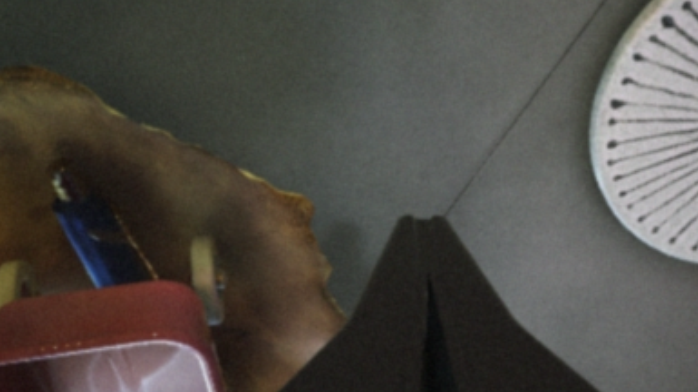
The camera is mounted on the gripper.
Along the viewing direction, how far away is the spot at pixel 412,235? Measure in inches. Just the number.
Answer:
3.6
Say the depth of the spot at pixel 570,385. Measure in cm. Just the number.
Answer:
6.3
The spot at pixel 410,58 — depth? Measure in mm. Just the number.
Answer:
216
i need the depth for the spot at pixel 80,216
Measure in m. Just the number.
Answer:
0.197
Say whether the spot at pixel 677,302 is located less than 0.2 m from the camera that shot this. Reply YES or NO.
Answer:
NO
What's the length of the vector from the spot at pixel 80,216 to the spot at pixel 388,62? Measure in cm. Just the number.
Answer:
8.4
